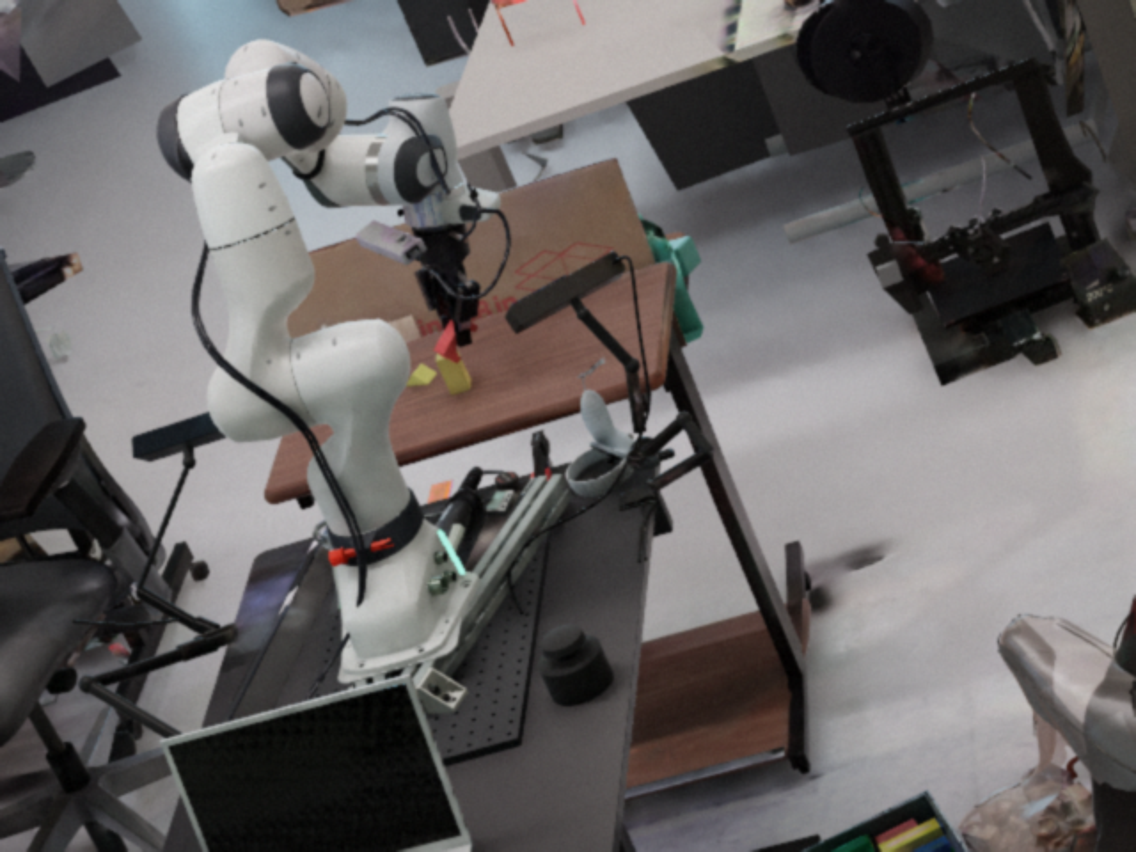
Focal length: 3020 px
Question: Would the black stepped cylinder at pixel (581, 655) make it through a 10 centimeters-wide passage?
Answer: Yep.

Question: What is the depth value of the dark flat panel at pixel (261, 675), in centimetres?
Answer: 388 centimeters.

